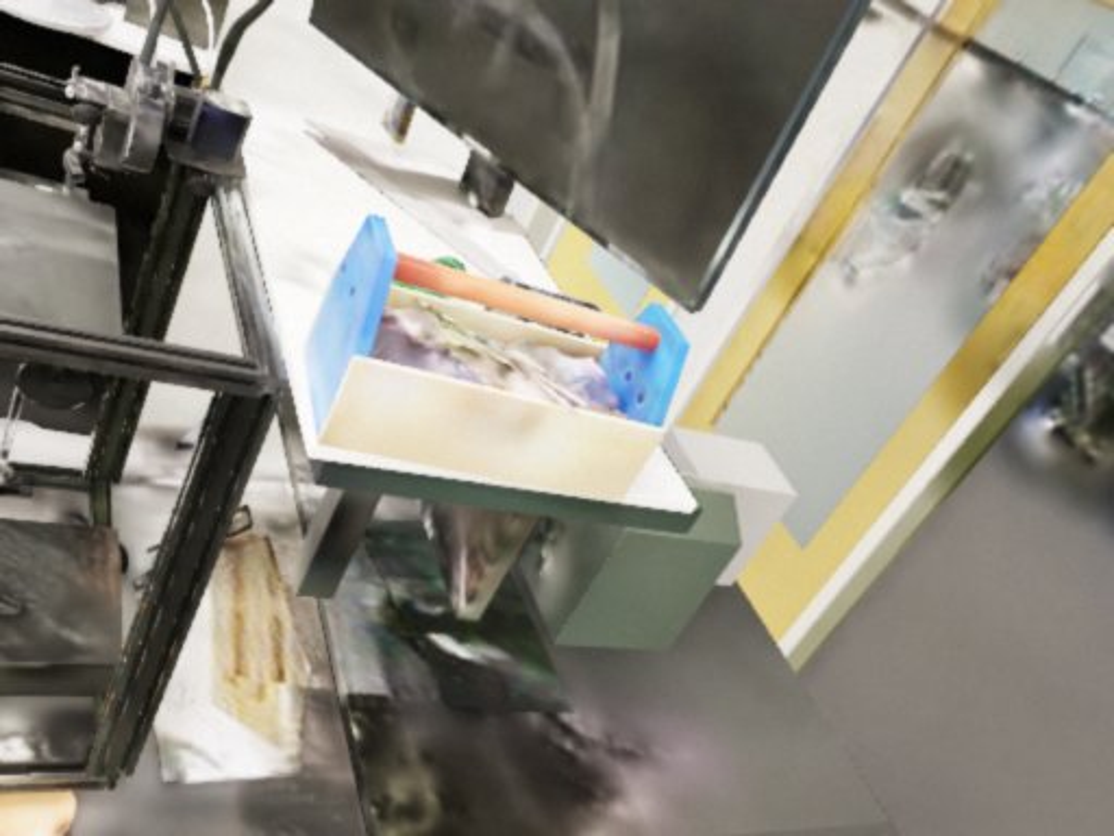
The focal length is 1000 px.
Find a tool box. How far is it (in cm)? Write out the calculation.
Pixel: (586, 423)
Edges: (313, 318), (661, 427)
Apparent size = sqrt((661 - 313)**2 + (427 - 318)**2) = 365 px
Real size ~ 26.2 cm
Distance from the camera = focal length * real size / apparent size = 1000 * 26.2 / 365 = 71.8 cm
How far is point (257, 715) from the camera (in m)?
1.041
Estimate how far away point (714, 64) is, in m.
0.884
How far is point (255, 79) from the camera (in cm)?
117.0
